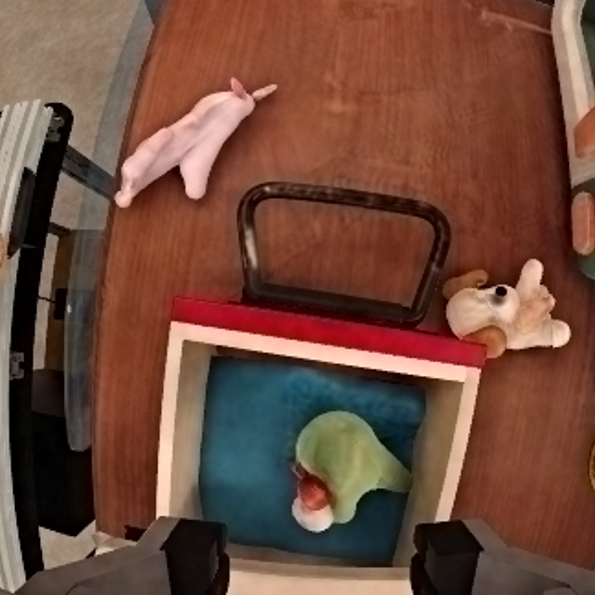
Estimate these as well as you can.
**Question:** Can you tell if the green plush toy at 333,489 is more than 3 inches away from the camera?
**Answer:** Yes

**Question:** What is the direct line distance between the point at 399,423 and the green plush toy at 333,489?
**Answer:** 2.3 inches

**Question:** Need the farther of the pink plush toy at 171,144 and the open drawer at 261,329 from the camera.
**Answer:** The pink plush toy

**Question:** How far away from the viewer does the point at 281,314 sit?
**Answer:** 5.5 inches

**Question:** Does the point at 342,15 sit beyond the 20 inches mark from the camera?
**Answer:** No

